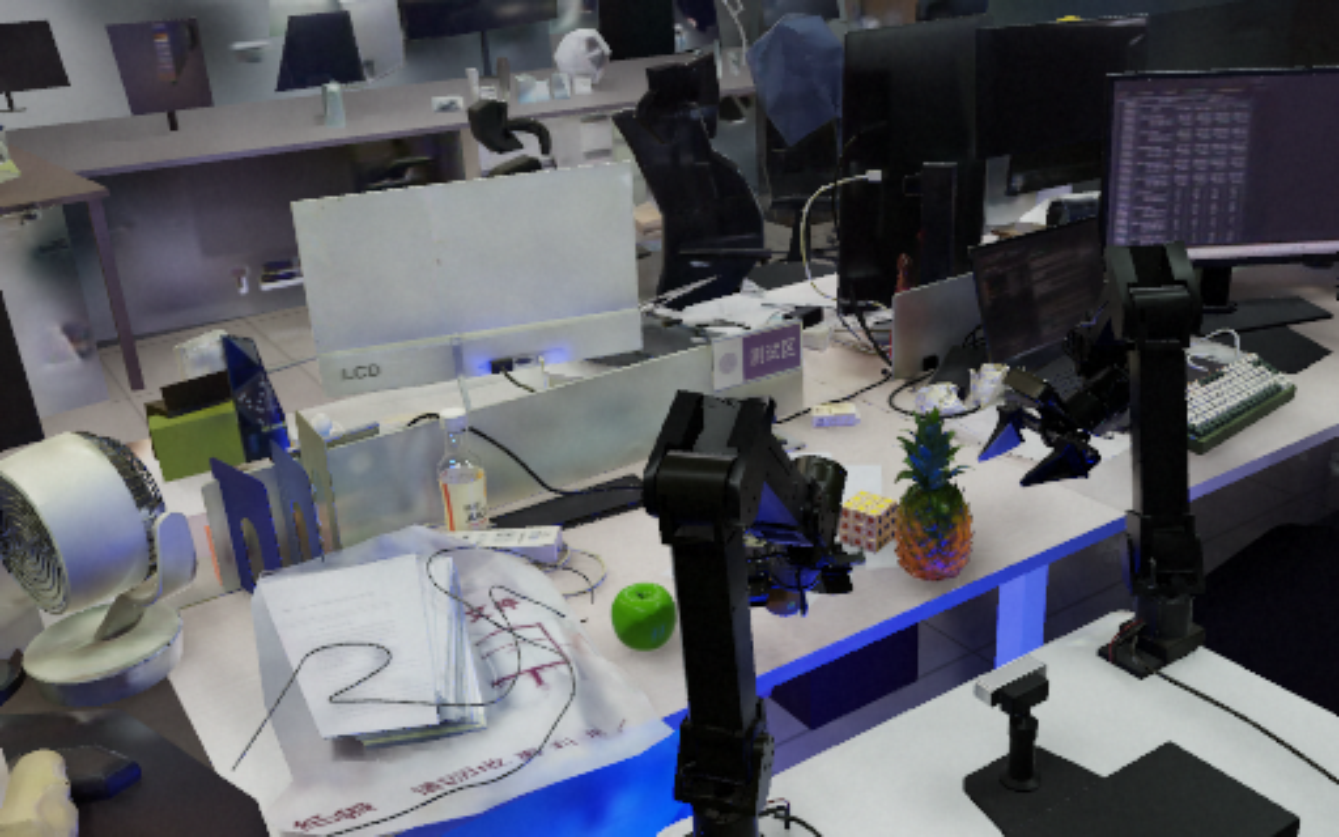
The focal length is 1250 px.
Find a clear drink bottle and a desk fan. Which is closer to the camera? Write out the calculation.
Clear drink bottle: at (464, 464), depth ≈ 171.6 cm
Desk fan: at (118, 534), depth ≈ 140.6 cm
Compare the depths: 140.6 < 171.6
Closer: desk fan
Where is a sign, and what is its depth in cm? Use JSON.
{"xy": [783, 349], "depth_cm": 208.7}
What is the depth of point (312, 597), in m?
1.497
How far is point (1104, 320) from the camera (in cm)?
154.7
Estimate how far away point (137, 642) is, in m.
1.505
